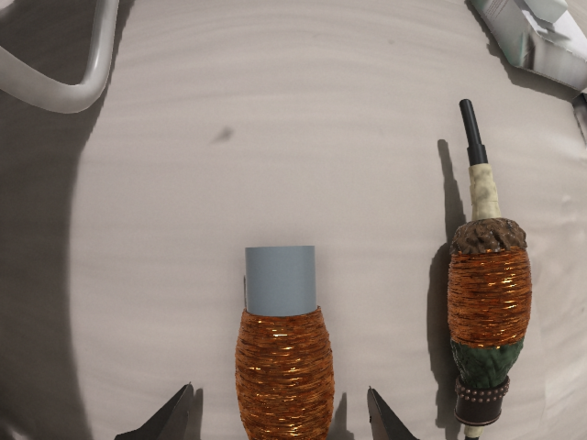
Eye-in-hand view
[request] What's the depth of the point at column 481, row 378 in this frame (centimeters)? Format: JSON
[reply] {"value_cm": 8.5}
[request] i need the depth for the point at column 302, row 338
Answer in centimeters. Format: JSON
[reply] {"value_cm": 8.3}
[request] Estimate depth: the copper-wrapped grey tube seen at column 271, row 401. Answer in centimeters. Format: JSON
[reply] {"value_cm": 7.7}
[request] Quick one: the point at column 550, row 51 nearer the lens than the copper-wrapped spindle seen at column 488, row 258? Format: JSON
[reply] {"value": false}
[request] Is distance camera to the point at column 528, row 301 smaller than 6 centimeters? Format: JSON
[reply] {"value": false}
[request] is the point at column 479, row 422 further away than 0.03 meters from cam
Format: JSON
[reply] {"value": true}
